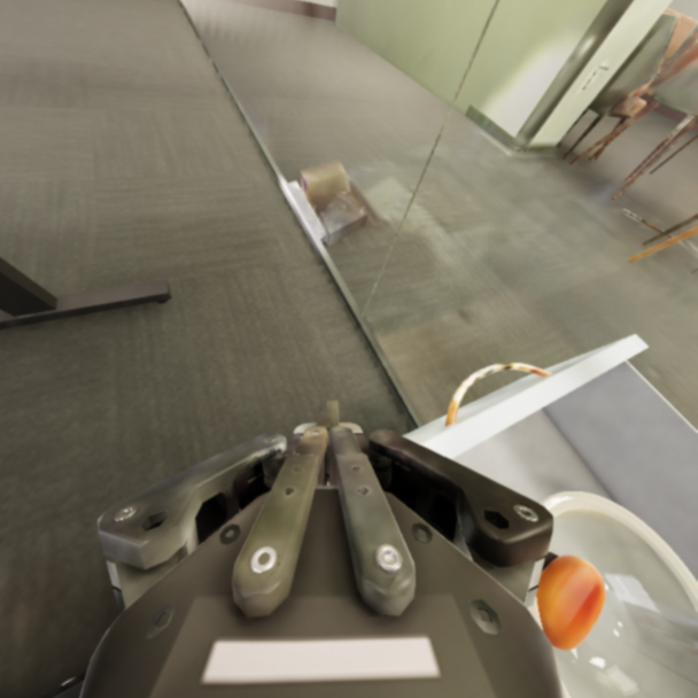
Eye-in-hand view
Question: Which way is the surface at (x=668, y=491), left or right of the gripper jaws?
Answer: Right

Question: Along the hand's up/down axis, how far is the surface at (x=668, y=491) from the gripper's pointing line in cm?
Answer: Down by 12.4 centimetres

Question: Which gripper-frame move puts the fingers right at the surface at (x=679, y=503) in cm?
Answer: Right by 37.6 centimetres, down by 13.3 centimetres and forward by 6.3 centimetres

Question: Where does the surface at (x=527, y=367) sit laterally compared with the fingertips in cm?
Answer: Right by 20.3 centimetres

Question: How far in the gripper's pointing direction does the surface at (x=668, y=491) lie beyond the fingertips in cm?
Answer: Roughly 6.9 centimetres

Question: Tell me whether the surface at (x=527, y=367) is above or below the gripper axis in the wrist view, and how far. (in cm)
Answer: Up by 1.2 centimetres

